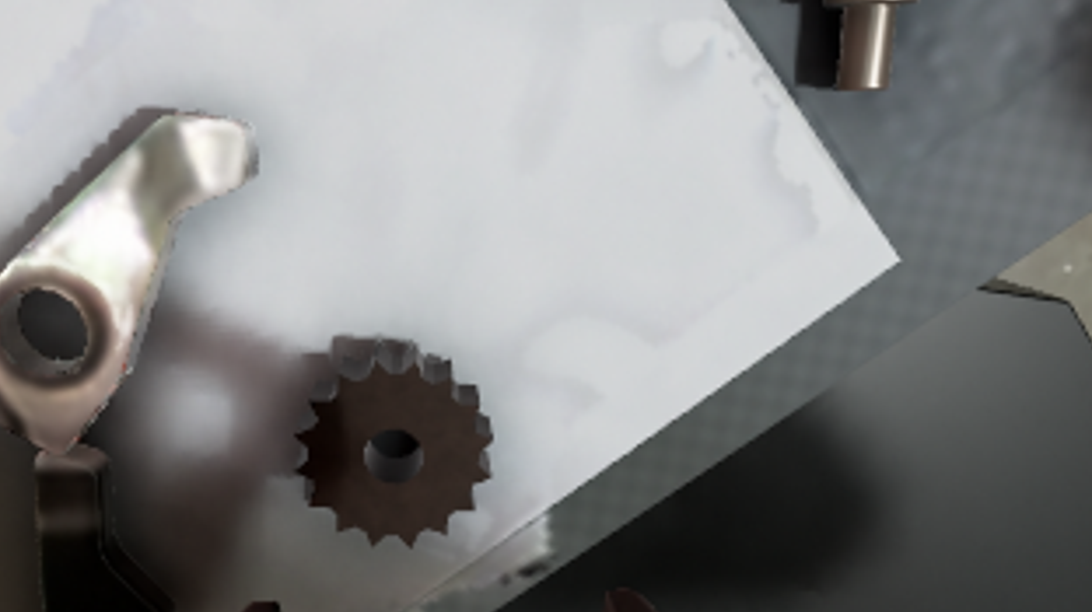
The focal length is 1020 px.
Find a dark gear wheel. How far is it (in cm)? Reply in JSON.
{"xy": [435, 480], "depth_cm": 16.2}
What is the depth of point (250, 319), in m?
0.17
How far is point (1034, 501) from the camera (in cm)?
78.2
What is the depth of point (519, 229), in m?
0.16
